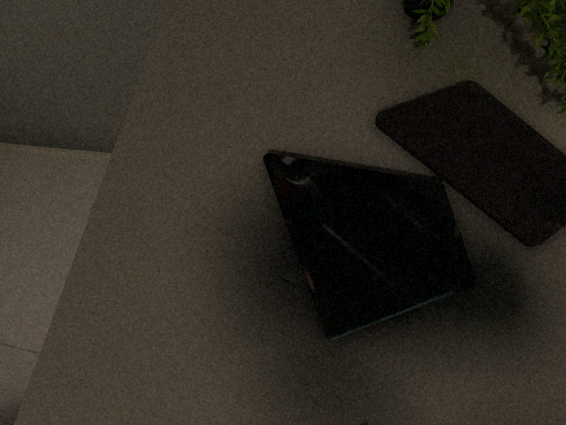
[request] Less than 70 centimetres from the camera: is that where the dark phone located at [410, 228] is?
Options: Yes | No
[reply] Yes
[request] I'd like the distance from the camera to point [66, 184].
Options: 532.7 centimetres | 214.1 centimetres | 135.7 centimetres | 337.7 centimetres
[reply] 135.7 centimetres
[request] Out of point [121, 42] and the green plant located at [553, 23], which one is the farther away?
Options: the green plant located at [553, 23] | point [121, 42]
[reply] point [121, 42]
[request] How far does point [11, 105] lie from the point of view of this shot?
Options: 40.4 centimetres | 106.8 centimetres | 65.7 centimetres
[reply] 106.8 centimetres
[request] Camera distance of the dark rectangular slab located at [530, 189]?
Options: 28.7 centimetres | 41.1 centimetres
[reply] 28.7 centimetres
[request] Q: distance between the dark phone located at [410, 228] and the green plant located at [553, 23]?
Options: 33.1 centimetres | 61.9 centimetres | 17.7 centimetres | 9.5 centimetres
[reply] 17.7 centimetres
[request] Which of point [321, 312] and point [82, 148] is the camera farther from?
Options: point [82, 148] | point [321, 312]
[reply] point [82, 148]
